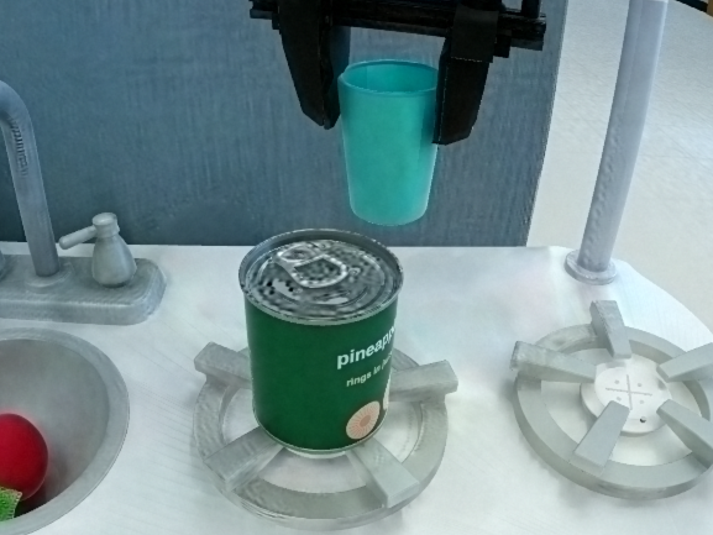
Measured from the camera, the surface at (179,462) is 0.290 m away.
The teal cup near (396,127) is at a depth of 0.203 m.
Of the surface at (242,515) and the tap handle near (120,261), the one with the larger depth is the tap handle near (120,261).
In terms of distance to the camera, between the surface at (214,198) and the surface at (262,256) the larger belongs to the surface at (214,198).
